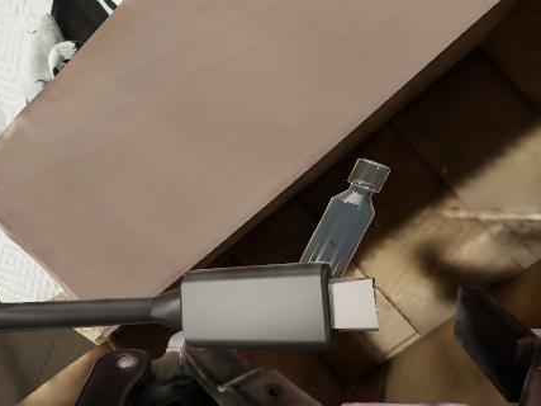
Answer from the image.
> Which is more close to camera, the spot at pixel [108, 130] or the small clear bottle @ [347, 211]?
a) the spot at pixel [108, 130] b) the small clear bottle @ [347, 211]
a)
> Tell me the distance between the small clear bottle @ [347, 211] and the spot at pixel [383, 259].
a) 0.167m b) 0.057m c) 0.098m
b)
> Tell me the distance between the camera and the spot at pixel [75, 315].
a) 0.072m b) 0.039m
a)
